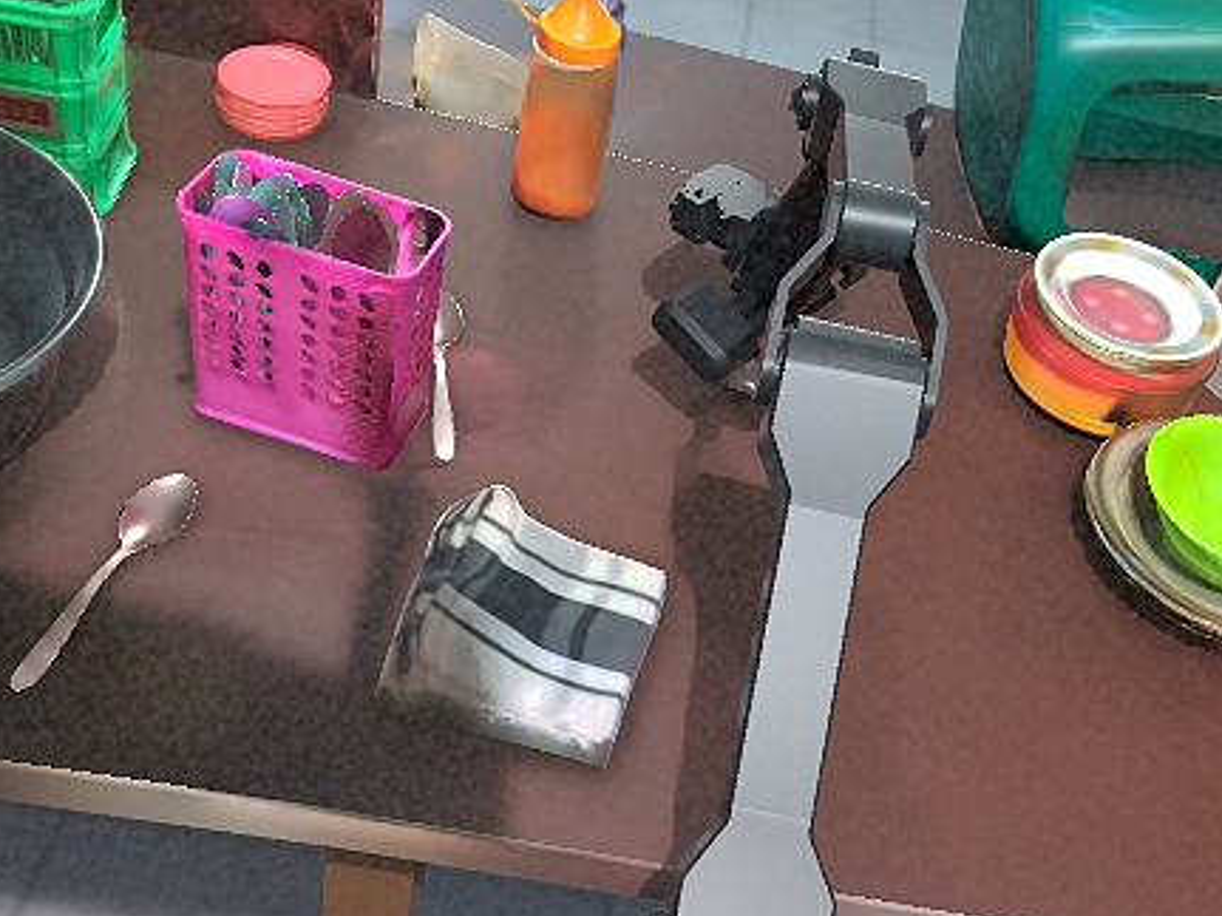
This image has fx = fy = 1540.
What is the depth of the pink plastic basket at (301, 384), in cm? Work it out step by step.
True size ~ 17.1 cm
Edges: (259, 433), (342, 179)
Size in the image = sqrt((342 - 259)**2 + (433 - 179)**2) = 267 px
Depth = focal length * true size / size in the image = 1540 * 17.1 / 267 = 98.6 cm
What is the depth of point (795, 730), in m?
0.68
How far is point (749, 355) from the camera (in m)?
1.00
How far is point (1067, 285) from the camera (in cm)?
115.7
